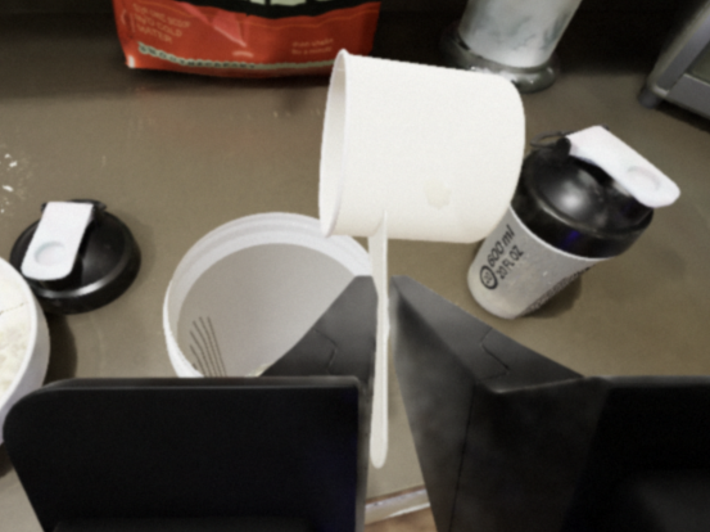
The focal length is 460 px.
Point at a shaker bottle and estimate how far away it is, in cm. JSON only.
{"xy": [529, 271], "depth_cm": 34.8}
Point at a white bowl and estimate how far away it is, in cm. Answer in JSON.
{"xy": [30, 368], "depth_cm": 27.6}
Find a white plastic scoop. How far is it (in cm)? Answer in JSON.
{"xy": [407, 166], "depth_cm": 10.4}
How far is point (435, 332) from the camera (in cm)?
7.4
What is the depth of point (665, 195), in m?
0.28
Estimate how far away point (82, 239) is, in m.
0.36
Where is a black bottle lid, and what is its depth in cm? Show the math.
Pixel: (103, 256)
Opposite edges: (41, 207), (110, 303)
Apparent size = sqrt((110 - 41)^2 + (303 - 207)^2) = 118 px
Real size ≈ 9.1 cm
Depth = focal length * real size / apparent size = 460 * 9.1 / 118 = 35.5 cm
